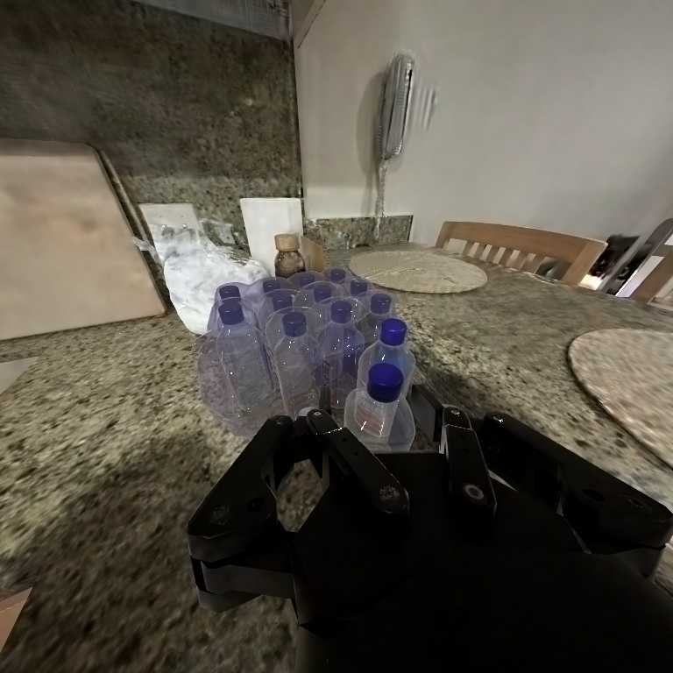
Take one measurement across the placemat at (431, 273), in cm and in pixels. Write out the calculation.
Actual size ~ 35.5 cm
Opposite edges: (348, 265), (487, 279)
Apparent size = sqrt((487 - 348)**2 + (279 - 265)**2) = 140 px
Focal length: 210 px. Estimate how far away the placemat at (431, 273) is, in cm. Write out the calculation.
Depth = focal length * actual size / apparent size = 210 * 35.5 / 140 = 53.2 cm
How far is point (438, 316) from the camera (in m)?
0.385
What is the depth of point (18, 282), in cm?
47.4
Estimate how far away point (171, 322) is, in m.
0.585
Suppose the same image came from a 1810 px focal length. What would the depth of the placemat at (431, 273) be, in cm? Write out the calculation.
Depth = focal length * actual size / apparent size = 1810 * 35.5 / 140 = 459.0 cm
